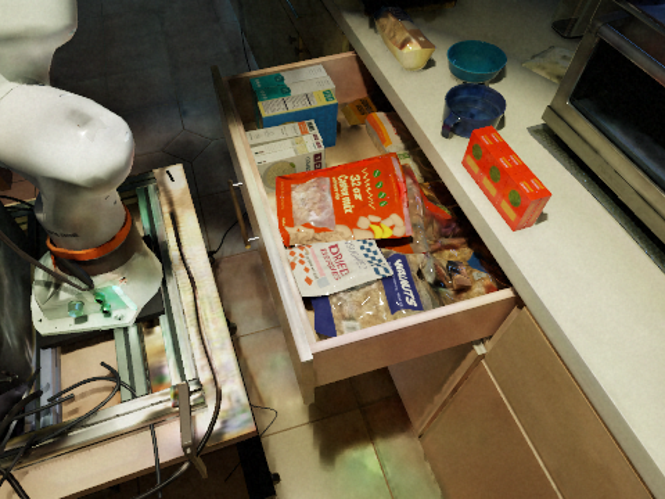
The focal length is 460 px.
Operator: is the red currant boxes at (492, 162) behind the orange snack bag at (377, 187) depth-wise
Robot: no
Operator: Check whether the distance from the camera to the dark blue container at (457, 110) is below 39 cm.
Robot: no
Operator: What margin of depth does point (190, 276) have over point (39, 2)?
Robot: Estimated 42.3 cm.
Operator: What's the depth to the cabinet door at (484, 424)?
Robot: I'd estimate 94.8 cm.
